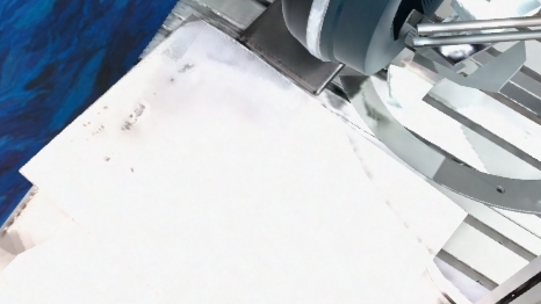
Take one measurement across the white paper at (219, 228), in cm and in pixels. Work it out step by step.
Actual span ≈ 20.9 cm
Edges: (162, 296), (325, 106)
Span in the image = √((325 - 162)² + (296 - 106)²) = 250 px
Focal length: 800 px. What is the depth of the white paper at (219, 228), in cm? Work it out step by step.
Distance from the camera = focal length · actual span / span in the image = 800 · 20.9 / 250 = 66.9 cm
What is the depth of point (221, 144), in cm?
65.6
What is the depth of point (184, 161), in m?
0.647
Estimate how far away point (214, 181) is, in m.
0.641
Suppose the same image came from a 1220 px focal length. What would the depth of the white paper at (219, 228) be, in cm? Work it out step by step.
Distance from the camera = focal length · actual span / span in the image = 1220 · 20.9 / 250 = 102.0 cm
